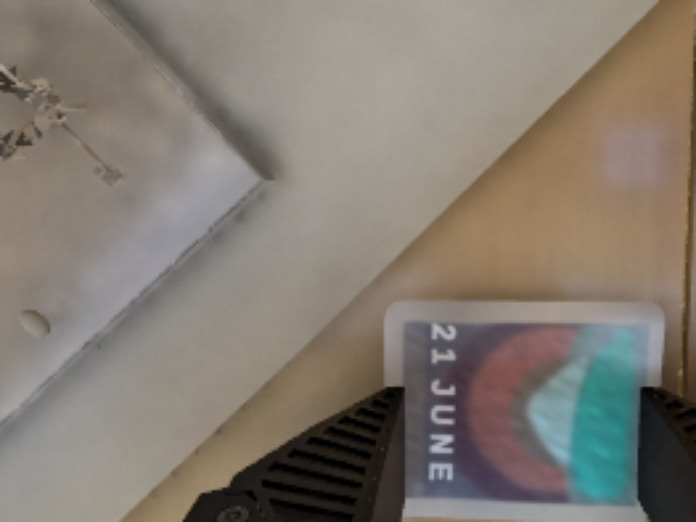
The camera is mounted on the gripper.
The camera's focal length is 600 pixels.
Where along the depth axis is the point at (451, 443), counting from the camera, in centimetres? 14.4 cm
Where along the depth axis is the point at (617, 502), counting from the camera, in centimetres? 13.8 cm
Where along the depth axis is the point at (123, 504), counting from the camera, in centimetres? 16.2 cm
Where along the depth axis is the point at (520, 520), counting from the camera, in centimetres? 14.4 cm
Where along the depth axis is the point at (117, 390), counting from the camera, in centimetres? 15.5 cm
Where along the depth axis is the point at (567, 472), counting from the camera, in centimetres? 13.9 cm
